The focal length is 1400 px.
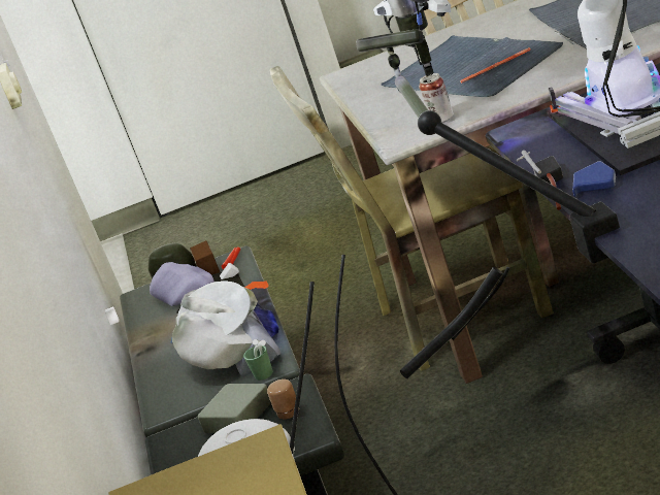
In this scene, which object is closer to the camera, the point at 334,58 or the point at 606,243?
the point at 606,243

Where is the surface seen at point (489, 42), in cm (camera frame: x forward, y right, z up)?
(405.5, 46.3, 59.4)

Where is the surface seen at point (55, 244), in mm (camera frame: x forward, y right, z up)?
(3332, -656, 6)

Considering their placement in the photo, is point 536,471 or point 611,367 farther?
point 611,367

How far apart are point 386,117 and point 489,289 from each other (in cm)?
92.0

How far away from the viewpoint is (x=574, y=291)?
13.747ft

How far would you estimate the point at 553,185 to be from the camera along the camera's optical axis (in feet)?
10.26

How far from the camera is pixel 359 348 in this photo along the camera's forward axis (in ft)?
14.07

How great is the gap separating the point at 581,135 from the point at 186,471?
1.36 m

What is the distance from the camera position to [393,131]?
3.71m

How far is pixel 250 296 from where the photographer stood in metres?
3.57

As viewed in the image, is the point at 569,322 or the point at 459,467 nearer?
the point at 459,467

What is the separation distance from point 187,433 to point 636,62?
1.38 meters

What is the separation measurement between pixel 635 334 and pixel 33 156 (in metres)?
1.71

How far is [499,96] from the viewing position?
3.70 m

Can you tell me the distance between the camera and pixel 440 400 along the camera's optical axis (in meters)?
3.91

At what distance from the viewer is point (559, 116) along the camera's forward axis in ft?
11.48
